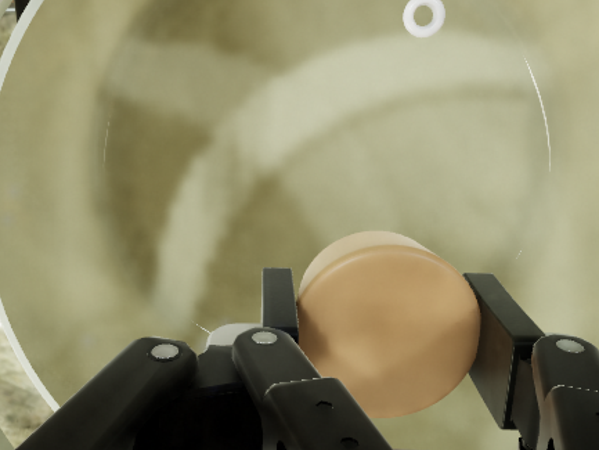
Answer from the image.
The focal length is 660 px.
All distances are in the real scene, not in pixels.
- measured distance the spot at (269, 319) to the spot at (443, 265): 4.2 cm
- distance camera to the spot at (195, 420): 11.7 cm
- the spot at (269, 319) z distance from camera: 13.8 cm
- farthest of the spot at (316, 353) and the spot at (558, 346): the spot at (316, 353)
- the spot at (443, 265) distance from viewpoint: 15.1 cm
